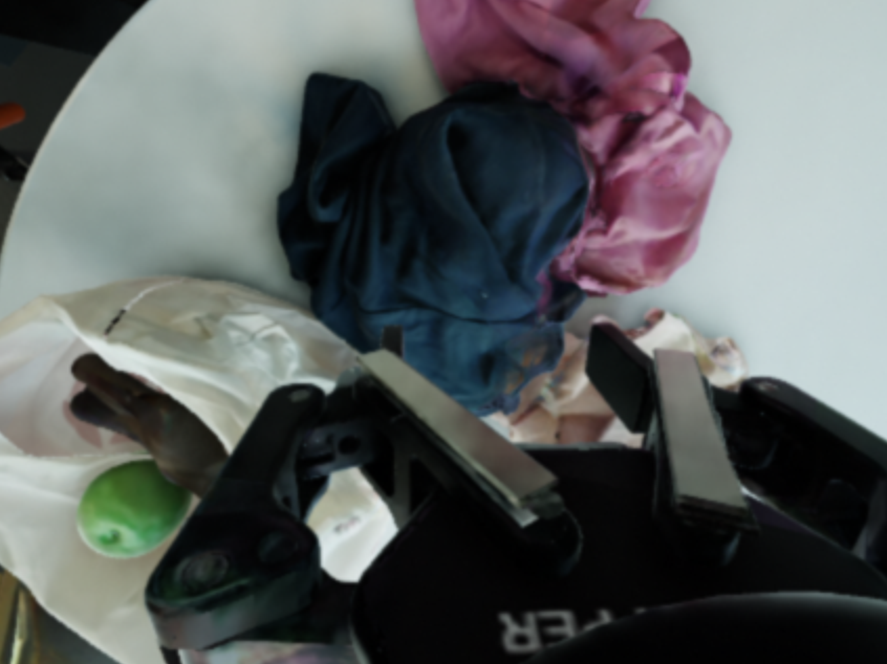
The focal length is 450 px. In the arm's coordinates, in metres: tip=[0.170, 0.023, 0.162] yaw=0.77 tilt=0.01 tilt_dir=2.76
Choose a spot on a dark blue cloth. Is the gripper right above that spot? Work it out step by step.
Dark blue cloth: pixel (378, 246)
Where the gripper would land: (458, 263)
Offset right in the image ≈ -0.051 m
Offset up in the image ≈ 0.008 m
Image right, in the arm's axes = (cos(yaw), sin(yaw)) = (cos(0.77), sin(0.77)) = (0.718, 0.696)
Image up, in the arm's axes = (-sin(yaw), cos(yaw)) = (-0.696, 0.718)
Move = offset right × image right + offset up × image up = -0.051 × (0.718, 0.696) + 0.008 × (-0.696, 0.718) = (-0.042, -0.030) m
Goal = tip + move = (0.170, 0.023) + (-0.042, -0.030) = (0.128, -0.007) m
Distance to move = √((-0.042)² + (-0.030)²) = 0.052 m
Lined up (within 0.02 m)? 0.052 ≥ 0.02, so no
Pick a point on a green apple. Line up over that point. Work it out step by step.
Green apple: pixel (126, 491)
Where the gripper would land: (458, 263)
Offset right in the image ≈ -0.250 m
Offset up in the image ≈ -0.186 m
Image right, in the arm's axes = (cos(yaw), sin(yaw)) = (cos(0.77), sin(0.77)) = (0.718, 0.696)
Image up, in the arm's axes = (-sin(yaw), cos(yaw)) = (-0.696, 0.718)
Move = offset right × image right + offset up × image up = -0.250 × (0.718, 0.696) + (-0.186) × (-0.696, 0.718) = (-0.050, -0.308) m
Goal = tip + move = (0.170, 0.023) + (-0.050, -0.308) = (0.120, -0.285) m
Distance to move = √((-0.050)² + (-0.308)²) = 0.312 m
Lined up to begin with (within 0.02 m)? 0.312 ≥ 0.02, so no
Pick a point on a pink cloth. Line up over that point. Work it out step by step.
Pink cloth: pixel (533, 9)
Where the gripper would land: (458, 263)
Offset right in the image ≈ 0.048 m
Offset up in the image ≈ 0.154 m
Image right, in the arm's axes = (cos(yaw), sin(yaw)) = (cos(0.77), sin(0.77)) = (0.718, 0.696)
Image up, in the arm's axes = (-sin(yaw), cos(yaw)) = (-0.696, 0.718)
Move = offset right × image right + offset up × image up = 0.048 × (0.718, 0.696) + 0.154 × (-0.696, 0.718) = (-0.073, 0.144) m
Goal = tip + move = (0.170, 0.023) + (-0.073, 0.144) = (0.097, 0.167) m
Distance to move = √((-0.073)² + 0.144²) = 0.161 m
Lined up to begin with (within 0.02 m)? 0.161 ≥ 0.02, so no
